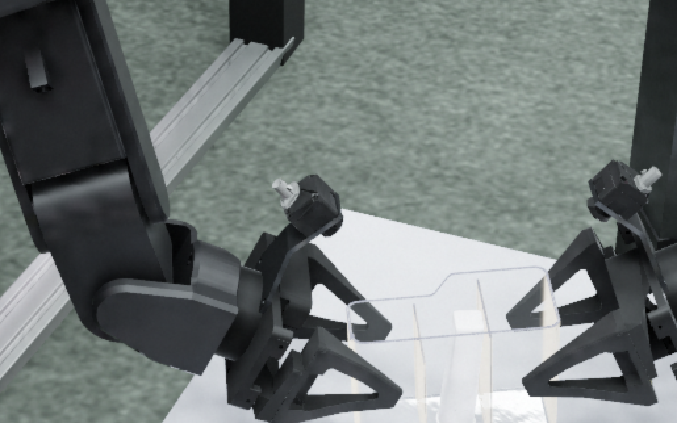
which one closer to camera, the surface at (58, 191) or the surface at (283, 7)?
surface at (58, 191)

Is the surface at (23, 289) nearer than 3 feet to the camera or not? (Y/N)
N

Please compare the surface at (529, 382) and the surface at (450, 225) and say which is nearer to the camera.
surface at (529, 382)

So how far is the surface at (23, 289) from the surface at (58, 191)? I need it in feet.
4.1

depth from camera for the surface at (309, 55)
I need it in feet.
9.5

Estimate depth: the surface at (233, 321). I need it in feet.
4.1

